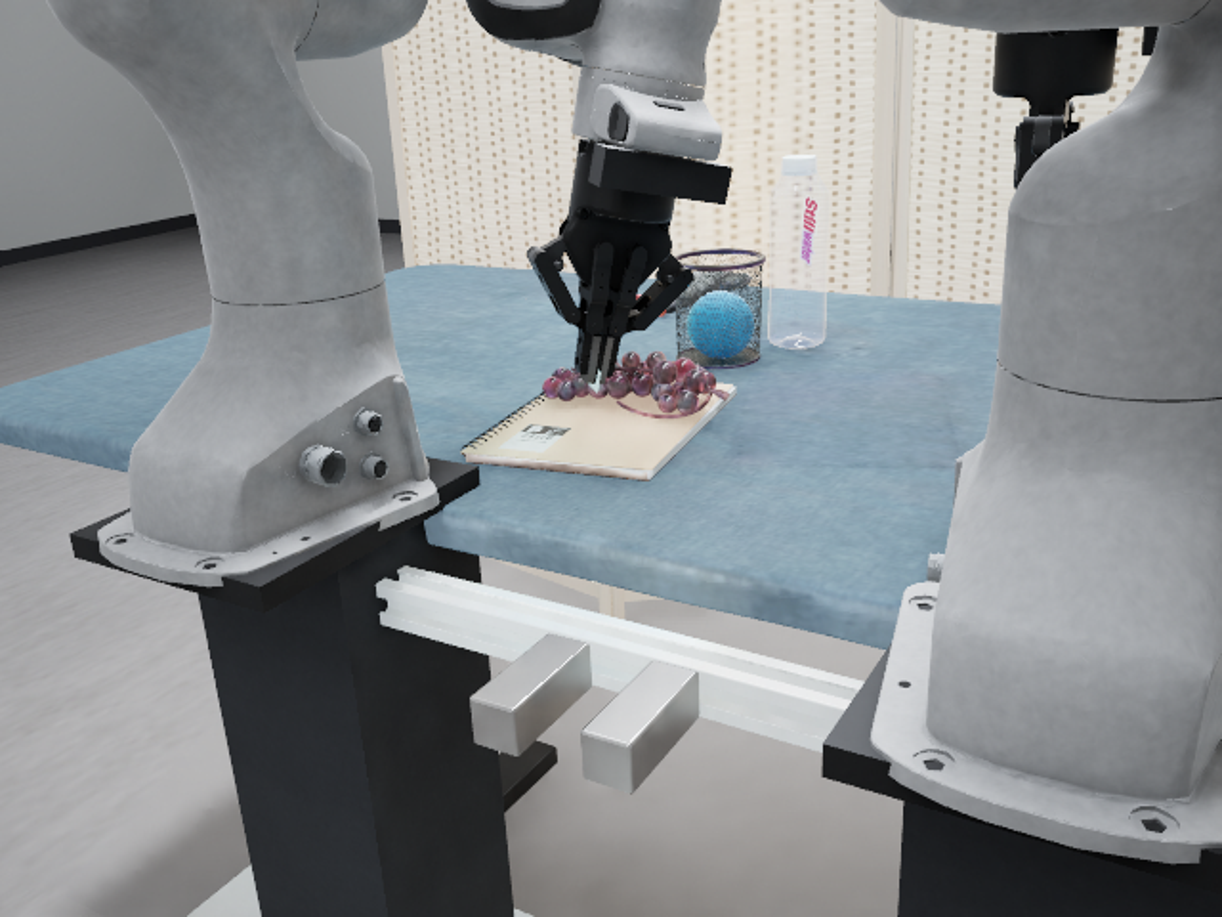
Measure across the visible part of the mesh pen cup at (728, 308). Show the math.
Actual size ≈ 8.1 cm
Edge pixels: (675, 308), (761, 308)
Size in pixels = 761 − 675 = 86 px
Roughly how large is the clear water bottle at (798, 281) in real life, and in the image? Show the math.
Actual size ≈ 16.2 cm
Edge pixels: (797, 349), (800, 173)
Size in pixels = √((800 − 797)² + (349 − 173)²) = 176 px
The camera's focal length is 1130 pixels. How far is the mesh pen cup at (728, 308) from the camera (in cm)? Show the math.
Distance from the camera = focal length × actual size / size in pixels = 1130 × 8.1 / 86 = 106.4 cm
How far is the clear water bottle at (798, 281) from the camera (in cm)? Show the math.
Distance from the camera = focal length × actual size / size in pixels = 1130 × 16.2 / 176 = 104.0 cm
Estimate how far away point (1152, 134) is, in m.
0.433
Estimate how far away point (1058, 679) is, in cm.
42.3
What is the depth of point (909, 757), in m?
0.454
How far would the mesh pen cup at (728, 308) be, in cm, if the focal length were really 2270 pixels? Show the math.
Distance from the camera = focal length × actual size / size in pixels = 2270 × 8.1 / 86 = 213.8 cm
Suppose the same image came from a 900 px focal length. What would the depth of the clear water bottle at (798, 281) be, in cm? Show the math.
Distance from the camera = focal length × actual size / size in pixels = 900 × 16.2 / 176 = 82.8 cm
